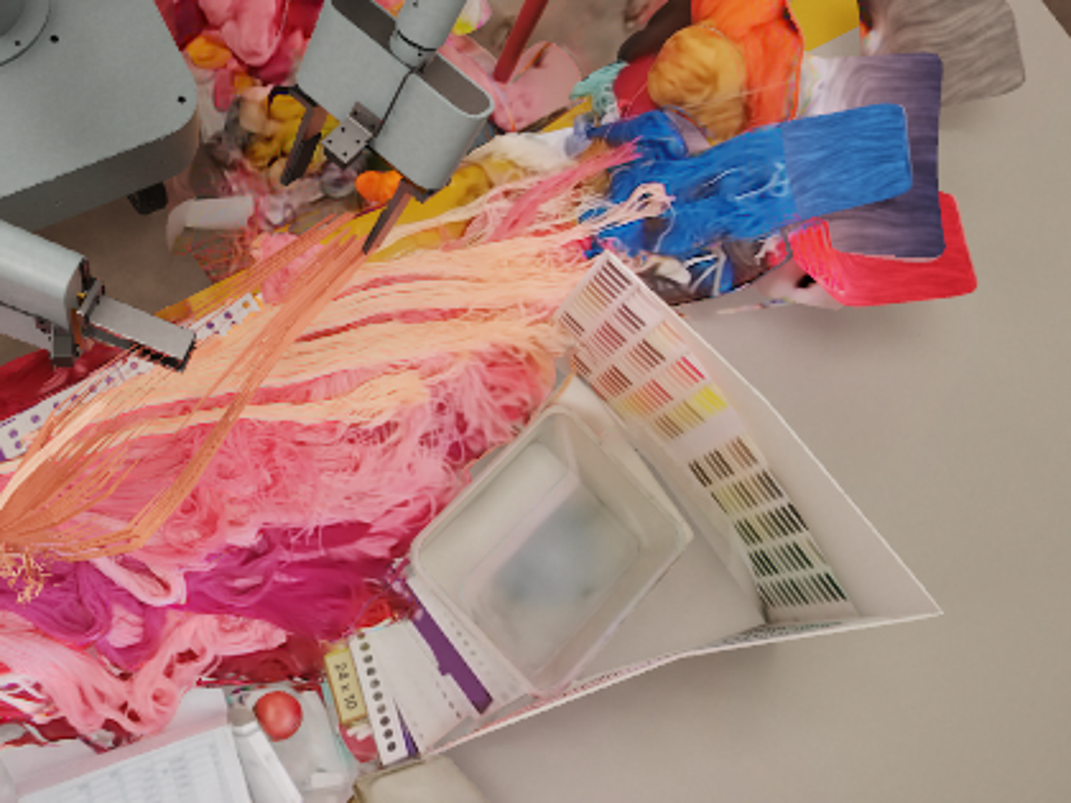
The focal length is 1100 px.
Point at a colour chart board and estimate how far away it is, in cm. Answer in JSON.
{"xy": [664, 373], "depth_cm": 118.7}
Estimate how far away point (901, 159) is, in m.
1.31
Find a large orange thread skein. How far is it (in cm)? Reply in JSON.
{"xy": [345, 258], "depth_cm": 103.9}
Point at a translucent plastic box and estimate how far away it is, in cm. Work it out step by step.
Location: (595, 554)
Edges: (469, 634), (632, 471)
Apparent size = sqrt((632 - 469)^2 + (634 - 471)^2) = 231 px
Real size: about 25.5 cm
Distance from the camera = focal length * real size / apparent size = 1100 * 25.5 / 231 = 121.4 cm
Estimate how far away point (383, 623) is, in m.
1.21
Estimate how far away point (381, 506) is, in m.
1.21
